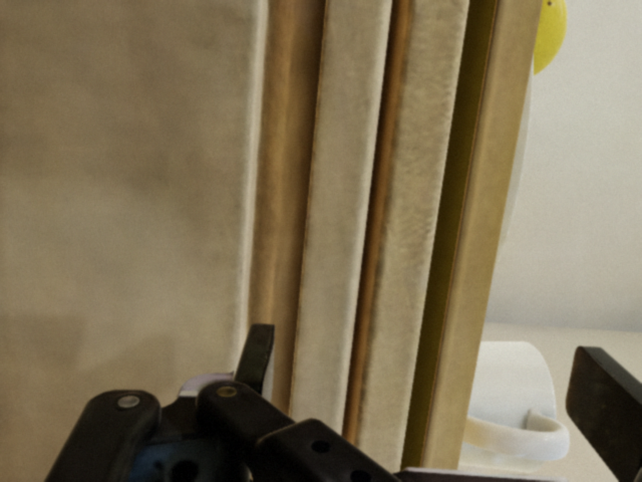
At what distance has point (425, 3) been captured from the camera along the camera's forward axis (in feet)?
0.61

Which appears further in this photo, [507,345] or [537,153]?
[537,153]

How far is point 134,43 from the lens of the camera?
0.597 feet

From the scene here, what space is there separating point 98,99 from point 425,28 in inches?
4.42

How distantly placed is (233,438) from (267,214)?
11.8cm

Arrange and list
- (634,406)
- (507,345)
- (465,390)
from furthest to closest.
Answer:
1. (507,345)
2. (465,390)
3. (634,406)

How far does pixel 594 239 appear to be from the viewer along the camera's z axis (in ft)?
3.34

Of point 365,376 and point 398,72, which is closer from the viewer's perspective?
point 398,72

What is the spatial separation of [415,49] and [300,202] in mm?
67

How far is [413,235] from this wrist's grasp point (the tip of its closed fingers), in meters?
0.05

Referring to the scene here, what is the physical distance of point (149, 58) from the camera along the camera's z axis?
0.18m

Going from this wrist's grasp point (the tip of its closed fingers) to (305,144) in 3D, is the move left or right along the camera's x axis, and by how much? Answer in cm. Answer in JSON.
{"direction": "left", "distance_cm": 3.5}

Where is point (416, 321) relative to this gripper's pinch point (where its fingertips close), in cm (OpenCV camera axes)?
(0.7, -0.2, 4.1)

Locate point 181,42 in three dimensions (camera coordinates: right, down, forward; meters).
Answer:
(-0.046, -0.065, 0.183)

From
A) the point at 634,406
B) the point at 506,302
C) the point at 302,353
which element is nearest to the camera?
the point at 634,406

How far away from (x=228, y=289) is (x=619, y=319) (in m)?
1.06

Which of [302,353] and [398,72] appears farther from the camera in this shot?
[302,353]

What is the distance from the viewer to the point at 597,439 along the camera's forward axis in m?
0.14

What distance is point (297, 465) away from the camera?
0.09 meters

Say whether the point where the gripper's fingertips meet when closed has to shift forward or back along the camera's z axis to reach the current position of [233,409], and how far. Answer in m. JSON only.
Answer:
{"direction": "back", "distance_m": 0.067}

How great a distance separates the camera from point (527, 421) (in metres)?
0.36

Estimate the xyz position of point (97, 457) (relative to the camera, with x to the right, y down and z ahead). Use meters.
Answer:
(-0.037, 0.036, 0.091)

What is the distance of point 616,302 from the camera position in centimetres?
105.5

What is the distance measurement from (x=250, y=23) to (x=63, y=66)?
6.3 cm

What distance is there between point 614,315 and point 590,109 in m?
0.39

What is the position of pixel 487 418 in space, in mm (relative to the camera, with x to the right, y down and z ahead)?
(108, 115, 363)

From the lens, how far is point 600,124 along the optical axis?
3.167ft
